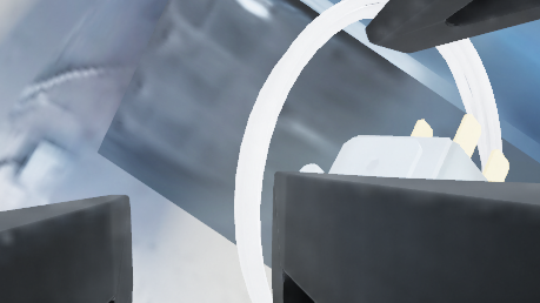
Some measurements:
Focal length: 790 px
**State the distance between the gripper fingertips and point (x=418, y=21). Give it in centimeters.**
8

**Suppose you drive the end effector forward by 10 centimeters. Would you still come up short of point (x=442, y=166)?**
No

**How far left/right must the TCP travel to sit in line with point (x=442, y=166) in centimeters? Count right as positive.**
5

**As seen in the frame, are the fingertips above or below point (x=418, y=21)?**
Below

